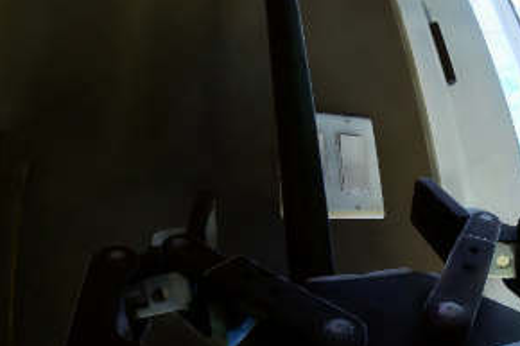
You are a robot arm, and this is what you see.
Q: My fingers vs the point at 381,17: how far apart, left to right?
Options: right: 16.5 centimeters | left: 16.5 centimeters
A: right: 16.5 centimeters
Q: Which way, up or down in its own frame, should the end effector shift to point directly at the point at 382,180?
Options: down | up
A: down
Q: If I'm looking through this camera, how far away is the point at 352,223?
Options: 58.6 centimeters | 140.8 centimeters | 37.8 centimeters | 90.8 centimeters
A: 37.8 centimeters
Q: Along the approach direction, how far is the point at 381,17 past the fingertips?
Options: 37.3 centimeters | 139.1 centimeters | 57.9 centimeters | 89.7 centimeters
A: 37.3 centimeters
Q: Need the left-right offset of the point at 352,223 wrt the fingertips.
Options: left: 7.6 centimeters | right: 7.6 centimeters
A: right: 7.6 centimeters
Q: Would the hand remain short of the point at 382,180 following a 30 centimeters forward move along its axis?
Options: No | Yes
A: No
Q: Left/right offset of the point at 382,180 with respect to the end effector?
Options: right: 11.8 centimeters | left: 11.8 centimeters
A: right: 11.8 centimeters
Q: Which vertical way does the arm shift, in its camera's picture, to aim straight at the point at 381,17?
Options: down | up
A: up
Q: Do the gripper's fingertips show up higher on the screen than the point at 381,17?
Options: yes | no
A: no
